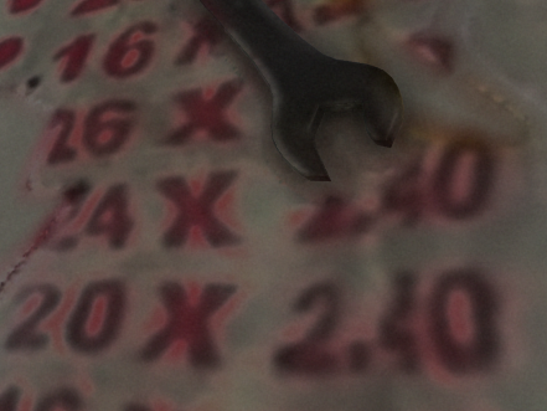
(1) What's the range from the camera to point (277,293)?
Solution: 11.5 cm
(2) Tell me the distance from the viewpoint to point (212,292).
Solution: 12.1 cm
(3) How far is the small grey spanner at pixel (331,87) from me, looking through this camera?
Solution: 11.9 cm
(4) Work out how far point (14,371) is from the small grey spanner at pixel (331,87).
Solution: 8.9 cm
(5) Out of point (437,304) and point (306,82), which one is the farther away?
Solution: point (306,82)
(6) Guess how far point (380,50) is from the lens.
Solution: 12.4 cm
